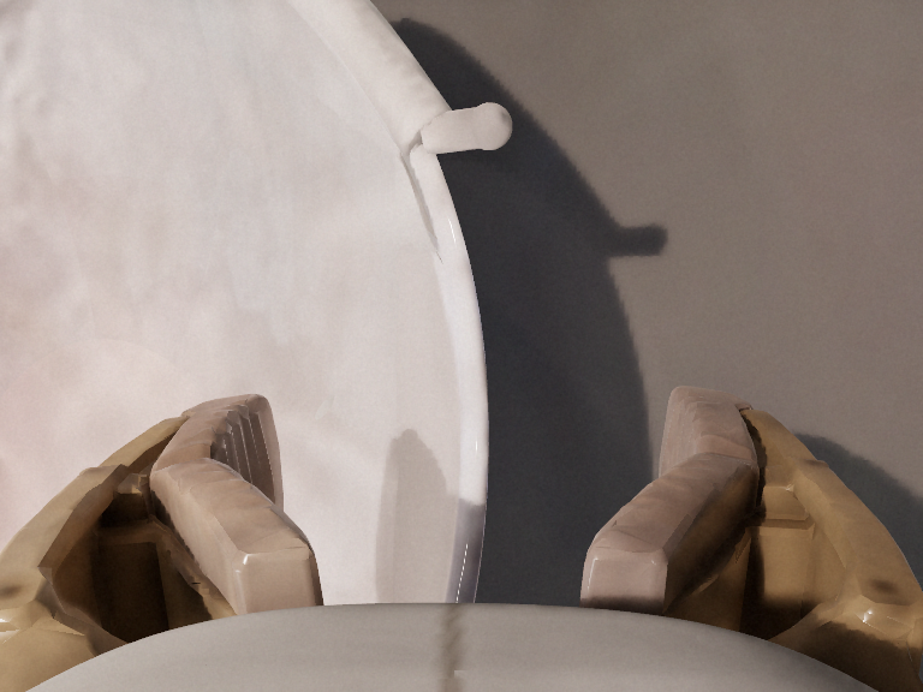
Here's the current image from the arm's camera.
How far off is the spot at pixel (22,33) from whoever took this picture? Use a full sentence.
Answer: The range from the camera to the spot at pixel (22,33) is 271 mm.
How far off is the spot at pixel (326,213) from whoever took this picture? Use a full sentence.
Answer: The range from the camera to the spot at pixel (326,213) is 243 mm.
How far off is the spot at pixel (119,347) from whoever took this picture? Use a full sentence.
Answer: The range from the camera to the spot at pixel (119,347) is 293 mm.
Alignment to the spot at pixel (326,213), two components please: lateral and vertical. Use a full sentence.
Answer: Aligning the claw with the spot at pixel (326,213) in the end effector's frame takes 35 mm to the left and 31 mm up.
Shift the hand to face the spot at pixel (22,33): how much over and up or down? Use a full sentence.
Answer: To line the gripper up with the spot at pixel (22,33), it should move 122 mm to the left and 73 mm up.
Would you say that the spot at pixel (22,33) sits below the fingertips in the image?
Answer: No.
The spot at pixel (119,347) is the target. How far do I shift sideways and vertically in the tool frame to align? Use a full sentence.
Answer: To center the spot at pixel (119,347) on the tool axis, the gripper moves 103 mm to the left and 16 mm down.
